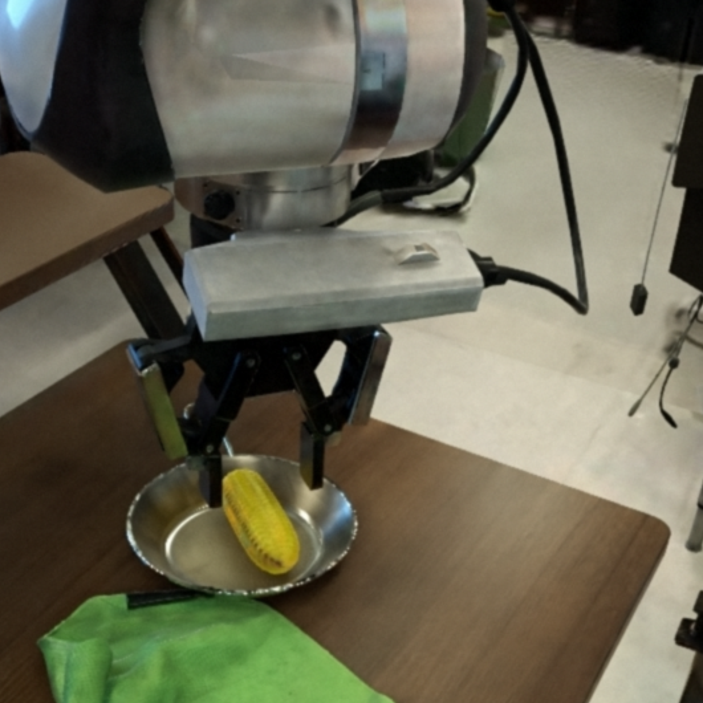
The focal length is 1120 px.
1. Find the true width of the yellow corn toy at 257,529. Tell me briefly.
3.1 cm wide.
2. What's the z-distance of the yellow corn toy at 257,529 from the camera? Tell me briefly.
66.3 cm, roughly.
